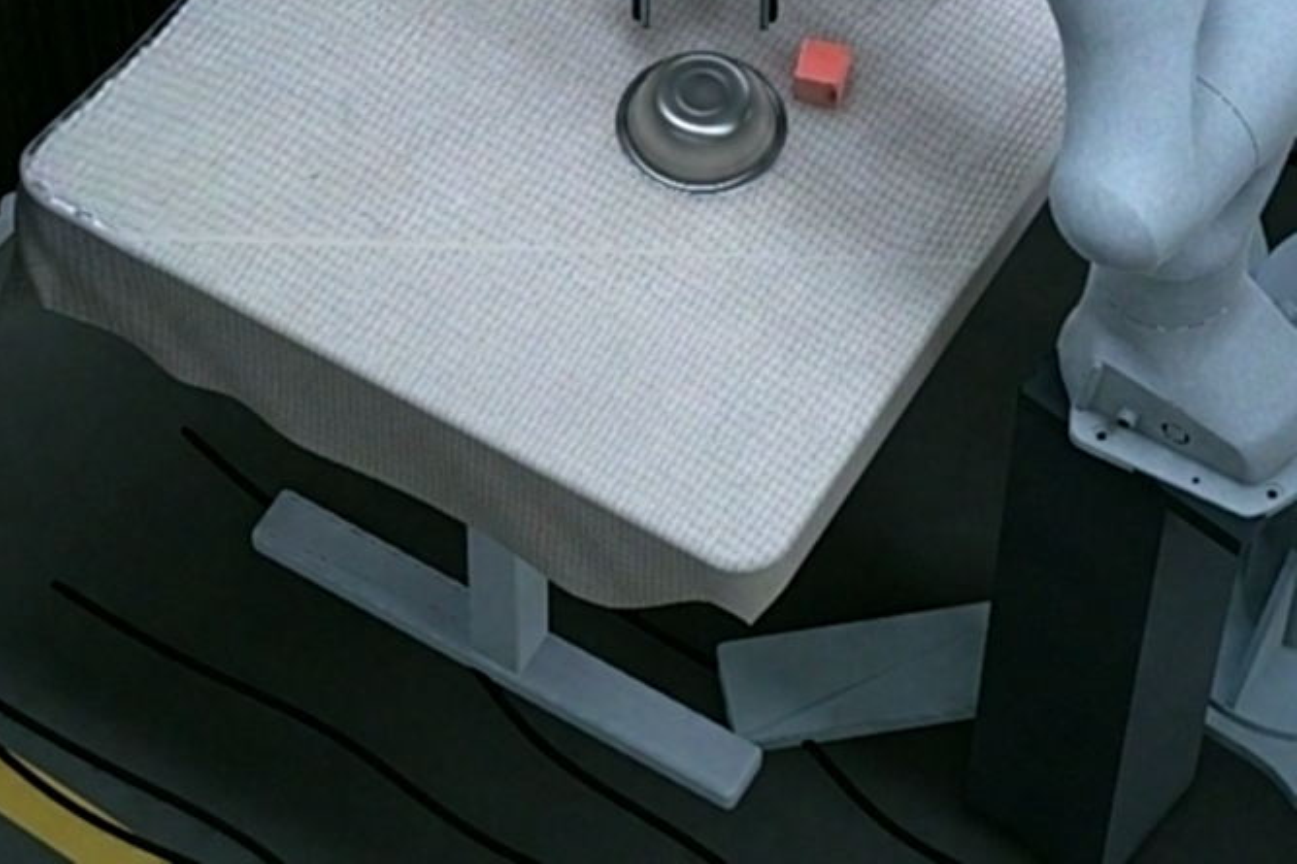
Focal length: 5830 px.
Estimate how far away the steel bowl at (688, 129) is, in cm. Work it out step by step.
True span ≈ 13.3 cm
Edge pixels: (615, 123), (787, 123)
Apparent span = 787 - 615 = 172 px
Depth = focal length · true span / apparent span = 5830 · 13.3 / 172 = 450.8 cm
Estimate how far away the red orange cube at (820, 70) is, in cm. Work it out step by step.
True span ≈ 5.0 cm
Edge pixels: (812, 104), (827, 43)
Apparent span = √((827 - 812)² + (104 - 43)²) = 63 px
Depth = focal length · true span / apparent span = 5830 · 5.0 / 63 = 462.7 cm
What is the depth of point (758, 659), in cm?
504.0
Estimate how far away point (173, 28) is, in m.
4.555
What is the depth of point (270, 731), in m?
5.028
